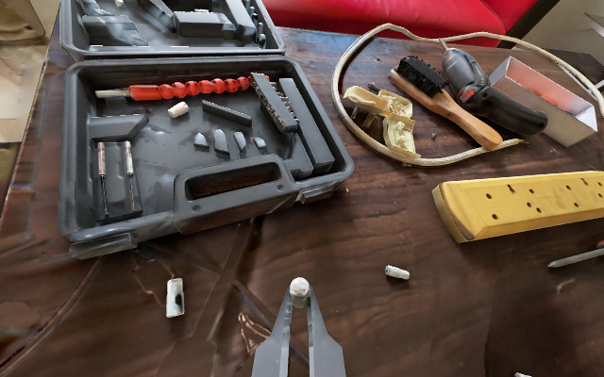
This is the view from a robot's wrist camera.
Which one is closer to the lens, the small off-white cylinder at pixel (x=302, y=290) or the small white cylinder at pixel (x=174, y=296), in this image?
small off-white cylinder
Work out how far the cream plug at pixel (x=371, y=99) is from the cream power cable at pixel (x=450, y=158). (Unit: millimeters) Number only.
123
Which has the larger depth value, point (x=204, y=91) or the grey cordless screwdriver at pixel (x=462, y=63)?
grey cordless screwdriver at pixel (x=462, y=63)
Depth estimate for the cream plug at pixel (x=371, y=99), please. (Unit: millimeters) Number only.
260
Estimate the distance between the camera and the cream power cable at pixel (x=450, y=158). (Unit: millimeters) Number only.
282
